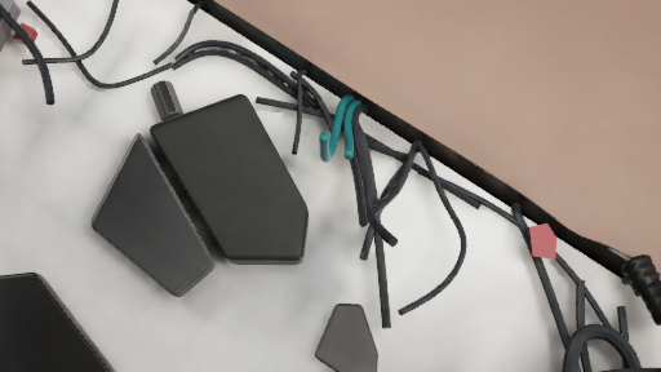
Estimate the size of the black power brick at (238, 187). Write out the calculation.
Real size ~ 10.8 cm
Edges: (196, 110), (281, 264)
Size in pixels = sqrt((281 - 196)**2 + (264 - 110)**2) = 176 px
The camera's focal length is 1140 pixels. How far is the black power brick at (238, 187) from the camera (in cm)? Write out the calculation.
Depth = focal length * real size / size in pixels = 1140 * 10.8 / 176 = 70.0 cm
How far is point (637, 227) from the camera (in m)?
0.70
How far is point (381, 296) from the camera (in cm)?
67.5
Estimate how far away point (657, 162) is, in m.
0.71
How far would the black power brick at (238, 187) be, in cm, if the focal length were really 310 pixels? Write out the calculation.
Depth = focal length * real size / size in pixels = 310 * 10.8 / 176 = 19.0 cm
